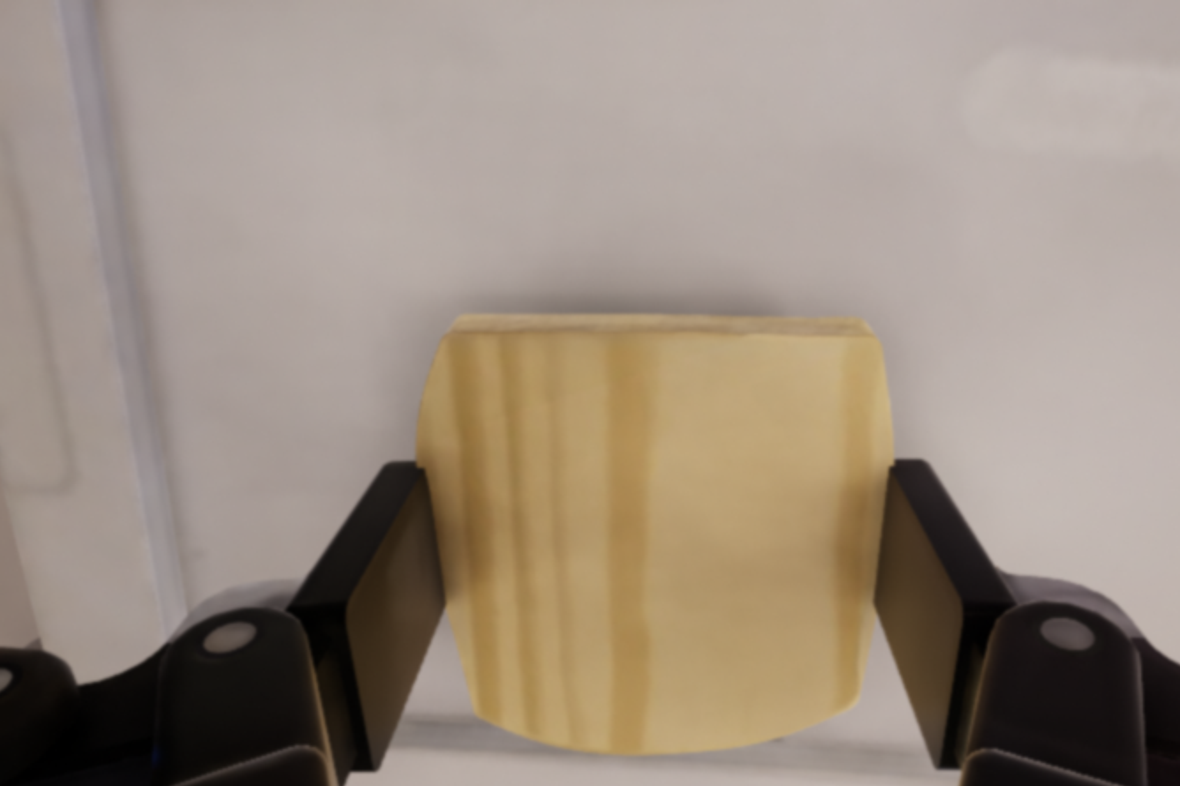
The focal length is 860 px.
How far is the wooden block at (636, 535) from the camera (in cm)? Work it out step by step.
Real size ≈ 6.2 cm
Edges: (436, 535), (881, 535)
Size in the image = 881 - 436 = 445 px
Depth = focal length × real size / size in the image = 860 × 6.2 / 445 = 12.0 cm
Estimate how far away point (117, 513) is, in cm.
13.9
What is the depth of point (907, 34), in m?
0.116
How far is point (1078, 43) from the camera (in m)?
0.117
